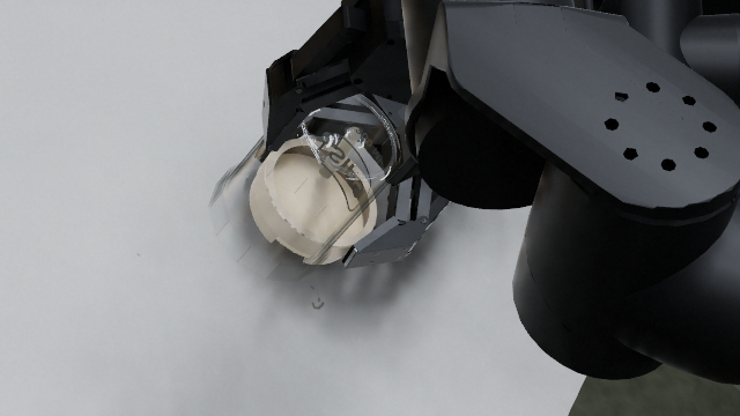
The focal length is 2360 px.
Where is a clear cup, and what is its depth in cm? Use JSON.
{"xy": [356, 146], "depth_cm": 130.5}
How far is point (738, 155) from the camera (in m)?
0.905
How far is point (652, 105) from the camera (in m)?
0.914
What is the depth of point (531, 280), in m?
0.963
